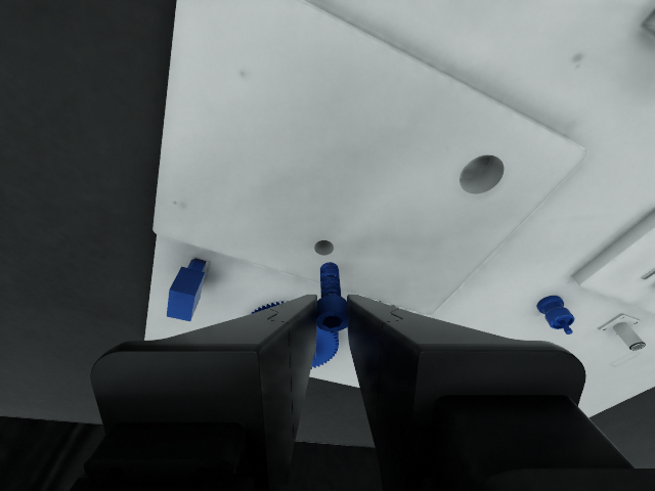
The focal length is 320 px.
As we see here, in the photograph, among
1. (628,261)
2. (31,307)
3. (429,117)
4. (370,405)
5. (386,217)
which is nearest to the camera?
(370,405)

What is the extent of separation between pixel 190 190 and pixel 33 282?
145 millimetres

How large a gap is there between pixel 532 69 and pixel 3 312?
0.323m

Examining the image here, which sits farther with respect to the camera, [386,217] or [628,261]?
[628,261]

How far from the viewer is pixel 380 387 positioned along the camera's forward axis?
7.7cm

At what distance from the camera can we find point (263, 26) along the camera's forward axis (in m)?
0.097

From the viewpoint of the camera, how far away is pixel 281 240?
149 mm

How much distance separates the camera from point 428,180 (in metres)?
0.130

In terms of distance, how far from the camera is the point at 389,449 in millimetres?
72

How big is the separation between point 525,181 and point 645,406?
1.068 ft

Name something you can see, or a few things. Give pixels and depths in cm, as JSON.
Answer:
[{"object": "blue grooved cylinder", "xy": [544, 306], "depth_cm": 19.3}, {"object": "blue bolt", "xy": [332, 308], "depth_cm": 11.6}]

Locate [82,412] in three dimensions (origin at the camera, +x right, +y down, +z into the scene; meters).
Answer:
(-0.233, 0.159, 0.307)

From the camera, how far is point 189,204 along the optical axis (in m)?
0.137

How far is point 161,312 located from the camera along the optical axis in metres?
0.203

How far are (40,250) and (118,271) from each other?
0.040 metres

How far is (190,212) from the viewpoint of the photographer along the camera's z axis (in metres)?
0.139

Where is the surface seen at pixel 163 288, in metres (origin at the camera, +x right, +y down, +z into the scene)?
(-0.096, 0.026, 0.189)

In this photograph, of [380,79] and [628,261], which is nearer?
[380,79]
